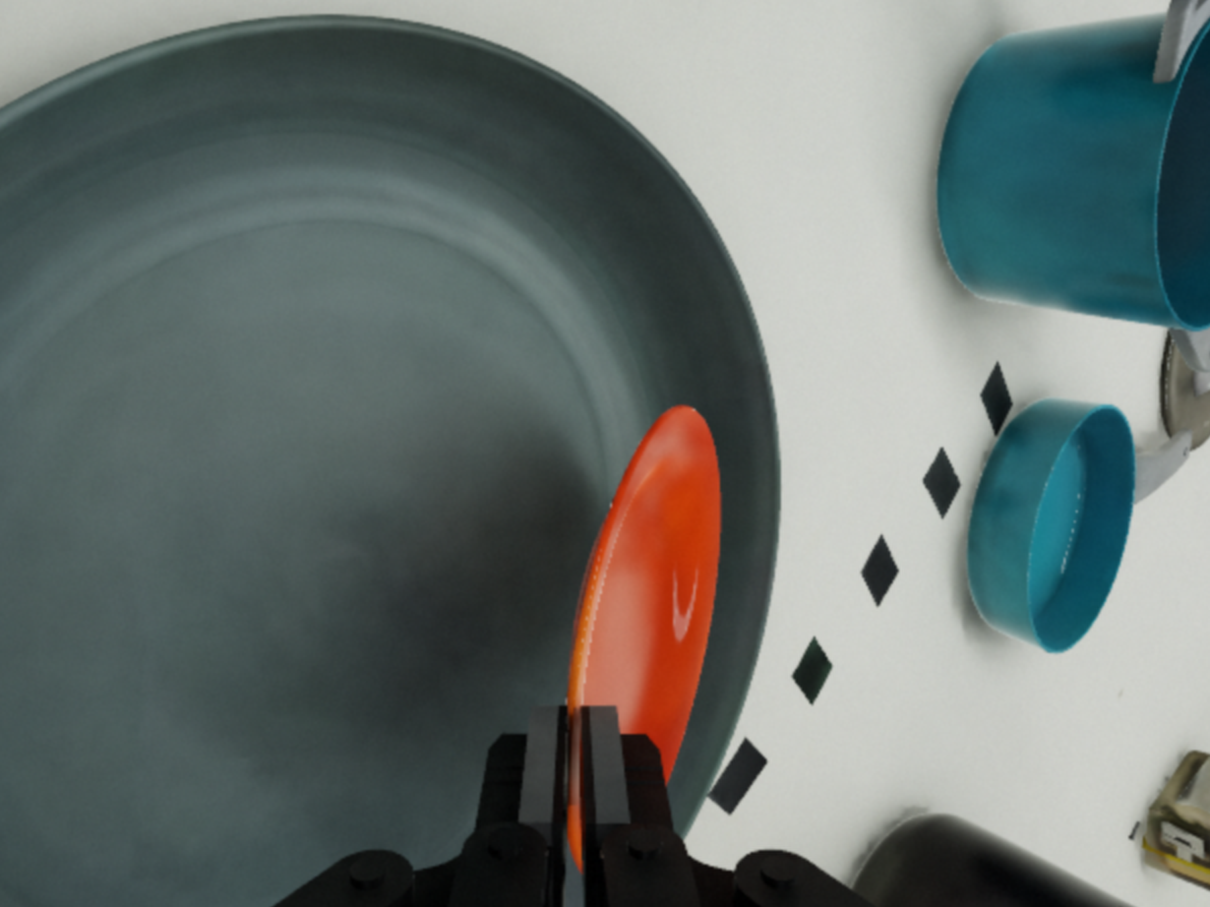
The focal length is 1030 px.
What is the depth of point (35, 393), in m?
0.194
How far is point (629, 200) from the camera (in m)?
0.257
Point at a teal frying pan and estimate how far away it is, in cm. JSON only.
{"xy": [1054, 531], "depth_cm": 50.0}
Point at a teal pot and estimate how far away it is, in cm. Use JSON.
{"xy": [1156, 141], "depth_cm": 32.7}
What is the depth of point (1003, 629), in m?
0.456
